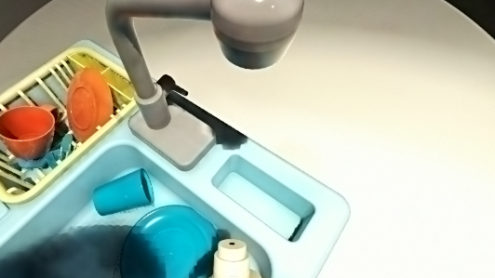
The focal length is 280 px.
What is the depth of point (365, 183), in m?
0.356
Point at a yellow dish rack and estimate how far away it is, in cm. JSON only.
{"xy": [117, 86], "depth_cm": 37.5}
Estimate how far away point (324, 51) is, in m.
0.482
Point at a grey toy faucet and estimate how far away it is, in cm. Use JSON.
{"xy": [255, 9], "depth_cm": 9.2}
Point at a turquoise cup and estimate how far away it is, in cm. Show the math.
Location: (117, 196)
Edge pixels: (93, 199), (151, 185)
Span in the image = sqrt((151 - 93)**2 + (199 - 185)**2) = 60 px
Real span ~ 6.3 cm
Depth = focal length * real span / span in the image = 280 * 6.3 / 60 = 29.4 cm
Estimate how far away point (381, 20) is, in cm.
51.4
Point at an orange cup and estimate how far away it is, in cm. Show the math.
Location: (32, 135)
Edge pixels: (25, 106), (29, 159)
Span in the image = sqrt((29 - 25)**2 + (159 - 106)**2) = 53 px
Real span ~ 6.5 cm
Depth = focal length * real span / span in the image = 280 * 6.5 / 53 = 34.3 cm
